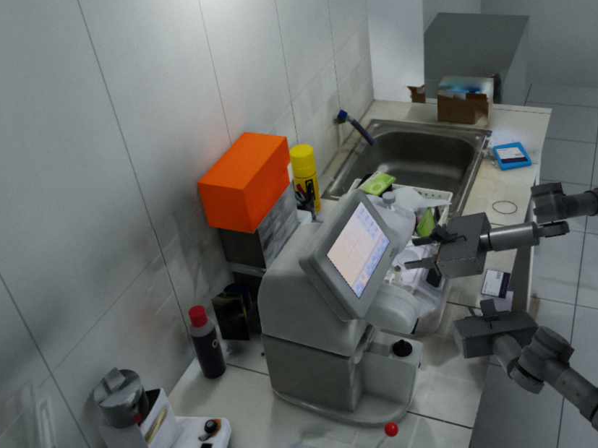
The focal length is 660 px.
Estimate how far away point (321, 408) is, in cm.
128.0
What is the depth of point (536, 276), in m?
2.784
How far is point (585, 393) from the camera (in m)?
1.031
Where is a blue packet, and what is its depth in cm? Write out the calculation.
Pixel: (510, 152)
Endpoints: (496, 158), (527, 153)
Apparent size = sqrt((527 - 496)^2 + (158 - 153)^2) = 31 px
Actual size ≈ 9.5 cm
Distance = focal length * actual size / apparent size = 660 * 9.5 / 31 = 202.3 cm
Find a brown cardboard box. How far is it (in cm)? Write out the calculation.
Pixel: (467, 96)
Endpoints: (437, 99), (493, 102)
Apparent size = sqrt((493 - 437)^2 + (102 - 99)^2) = 56 px
Actual size ≈ 18.3 cm
Distance = focal length * actual size / apparent size = 660 * 18.3 / 56 = 215.7 cm
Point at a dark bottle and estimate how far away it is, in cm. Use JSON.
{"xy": [206, 328], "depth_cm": 132.5}
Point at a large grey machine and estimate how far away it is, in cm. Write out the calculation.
Pixel: (348, 367)
Endpoints: (261, 329), (414, 297)
Apparent size = sqrt((414 - 261)^2 + (329 - 297)^2) = 156 px
Actual size ≈ 29.2 cm
Distance = focal length * actual size / apparent size = 660 * 29.2 / 156 = 123.5 cm
